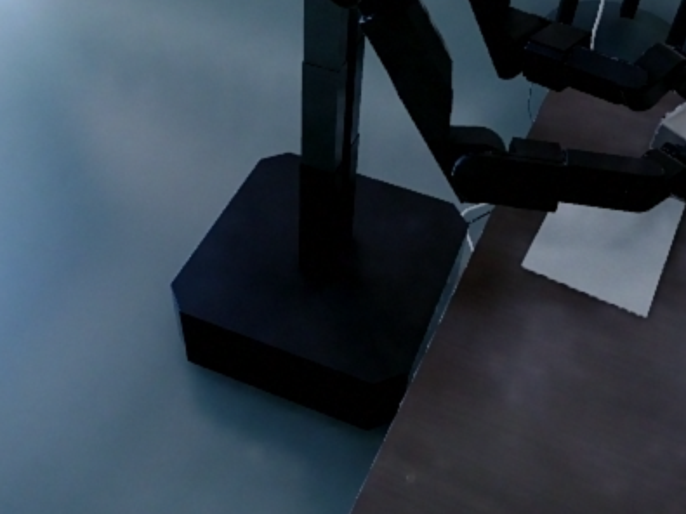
At what distance from the camera does the spot at (499,447) appear? Roughly is fine.
Answer: 111 centimetres.
Give me the depth of the spot at (563,160). Roughly is fine.
Answer: 119 centimetres.
Could you check which is nearer to the camera, the spot at (139,94) or the spot at (94,441)?
Answer: The spot at (94,441).
Which is closer to the camera if you compare the spot at (598,37) and the spot at (348,4)?
Answer: The spot at (348,4).
